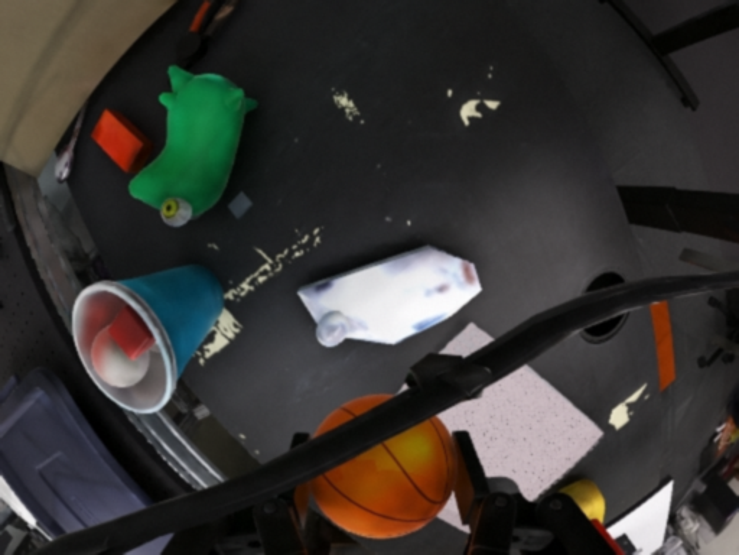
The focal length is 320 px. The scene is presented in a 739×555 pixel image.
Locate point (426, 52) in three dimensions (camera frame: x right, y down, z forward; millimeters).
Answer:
(48, -190, 226)

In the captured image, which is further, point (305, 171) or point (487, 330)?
point (487, 330)

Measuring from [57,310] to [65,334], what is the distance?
2.9cm

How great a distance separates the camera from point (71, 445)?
202mm

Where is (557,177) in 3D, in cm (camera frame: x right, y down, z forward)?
(17.0, -9.0, 24.9)

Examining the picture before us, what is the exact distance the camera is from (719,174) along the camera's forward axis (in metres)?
0.863

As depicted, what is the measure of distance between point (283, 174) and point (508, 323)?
0.242 meters

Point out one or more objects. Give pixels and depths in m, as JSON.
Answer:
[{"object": "pliers", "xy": [192, 48], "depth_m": 0.210}, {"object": "teal cup", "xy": [176, 299], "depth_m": 0.198}, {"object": "red block", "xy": [132, 328], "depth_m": 0.154}, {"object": "orange block", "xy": [130, 153], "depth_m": 0.230}, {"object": "green toy", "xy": [210, 138], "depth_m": 0.197}]

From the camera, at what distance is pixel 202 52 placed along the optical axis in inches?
8.66

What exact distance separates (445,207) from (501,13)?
0.654 feet

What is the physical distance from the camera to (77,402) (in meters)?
0.236

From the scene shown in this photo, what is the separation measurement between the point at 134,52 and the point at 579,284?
1.702ft

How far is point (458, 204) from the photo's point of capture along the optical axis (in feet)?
0.848

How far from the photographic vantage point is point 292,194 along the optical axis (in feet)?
0.851

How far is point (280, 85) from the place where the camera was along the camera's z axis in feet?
0.773

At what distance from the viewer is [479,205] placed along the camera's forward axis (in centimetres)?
25.8

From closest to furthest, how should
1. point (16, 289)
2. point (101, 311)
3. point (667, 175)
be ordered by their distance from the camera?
point (101, 311)
point (16, 289)
point (667, 175)
